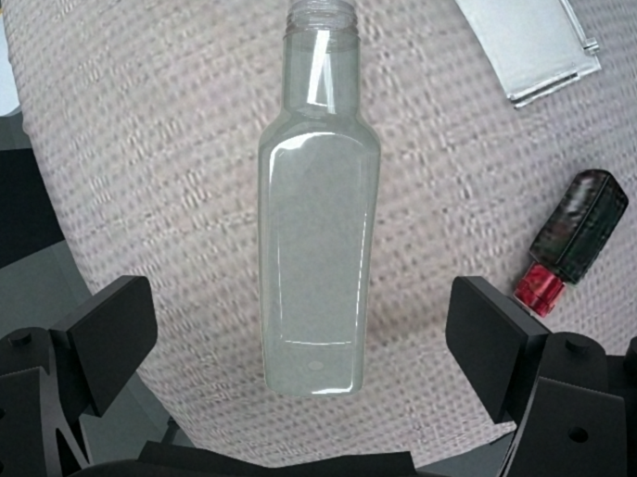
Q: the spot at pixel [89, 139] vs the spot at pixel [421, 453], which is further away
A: spot at pixel [421, 453]
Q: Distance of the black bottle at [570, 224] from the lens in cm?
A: 18.6
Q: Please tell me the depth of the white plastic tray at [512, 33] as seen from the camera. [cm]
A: 18.0
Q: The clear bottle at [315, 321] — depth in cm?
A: 16.4
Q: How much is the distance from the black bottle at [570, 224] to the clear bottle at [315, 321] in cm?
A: 17.3
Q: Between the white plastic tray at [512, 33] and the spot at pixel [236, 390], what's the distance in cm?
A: 32.2
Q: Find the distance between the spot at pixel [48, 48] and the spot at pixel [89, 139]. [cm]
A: 8.9
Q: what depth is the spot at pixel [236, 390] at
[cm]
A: 24.6
